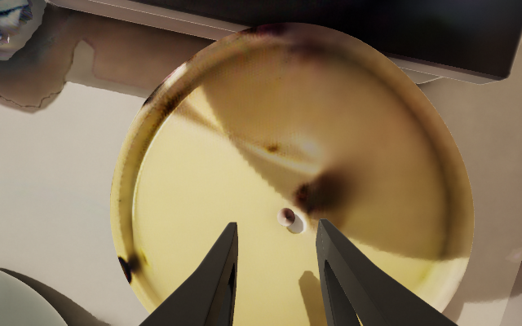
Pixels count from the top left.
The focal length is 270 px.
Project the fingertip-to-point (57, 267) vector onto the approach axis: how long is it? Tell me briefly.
9.4 centimetres or so.
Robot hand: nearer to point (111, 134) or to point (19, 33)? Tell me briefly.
Looks like point (111, 134).
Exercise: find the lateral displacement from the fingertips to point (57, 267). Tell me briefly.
Maybe 20.8 centimetres left.
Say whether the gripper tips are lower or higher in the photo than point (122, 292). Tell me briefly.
The gripper tips are higher in the photo.
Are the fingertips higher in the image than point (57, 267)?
Yes.
